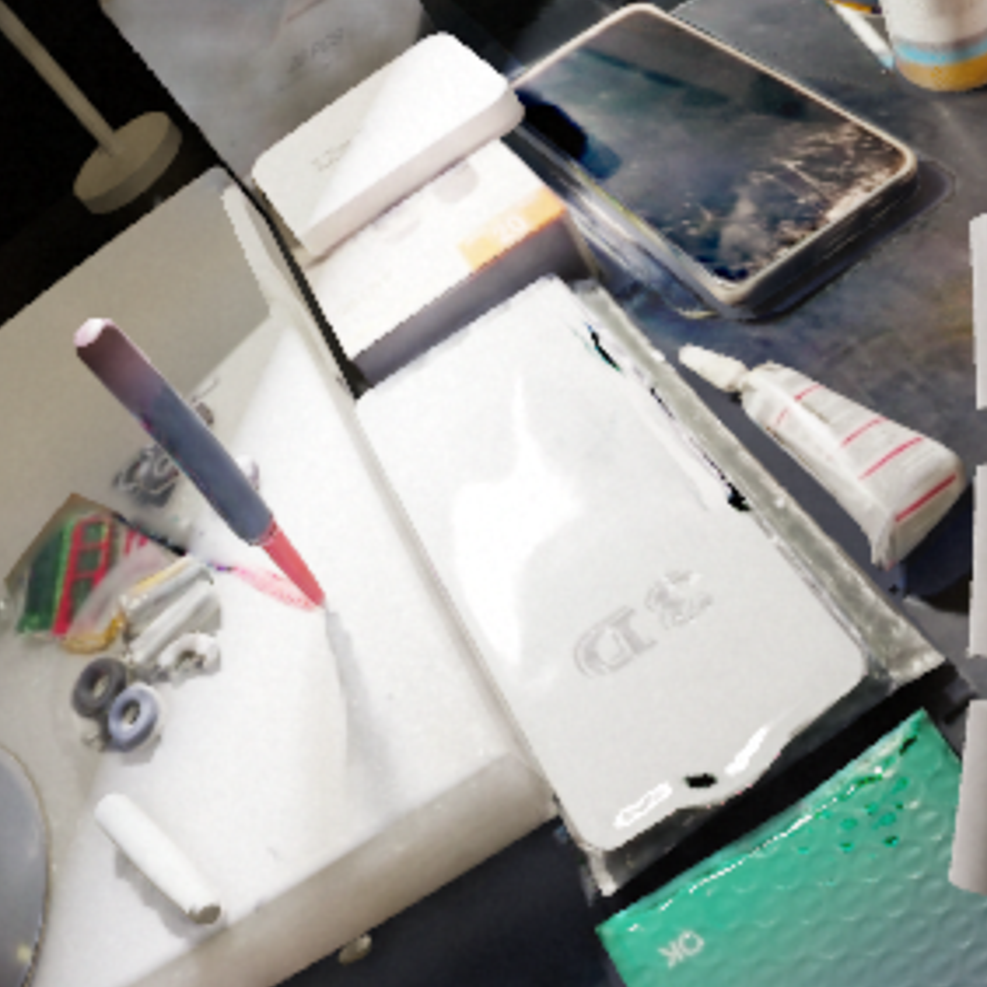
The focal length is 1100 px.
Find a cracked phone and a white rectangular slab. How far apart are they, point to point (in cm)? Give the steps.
Cracked phone: pixel (799, 159), depth ≈ 32.6 cm
White rectangular slab: pixel (495, 446), depth ≈ 30.5 cm
Gap in the image plane ≈ 13.1 cm
Depth gap = 32.6 − 30.5 = 2.1 cm
Straight-line distance = √(gap in the image plane² + depth gap²) = √(13.1² + 2.1²) = 13.3 cm
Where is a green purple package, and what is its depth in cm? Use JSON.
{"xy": [841, 974], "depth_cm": 20.8}
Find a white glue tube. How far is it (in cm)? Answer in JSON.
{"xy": [890, 481], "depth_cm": 24.8}
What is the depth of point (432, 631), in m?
0.258
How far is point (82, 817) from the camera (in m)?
0.271
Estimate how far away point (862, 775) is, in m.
0.230
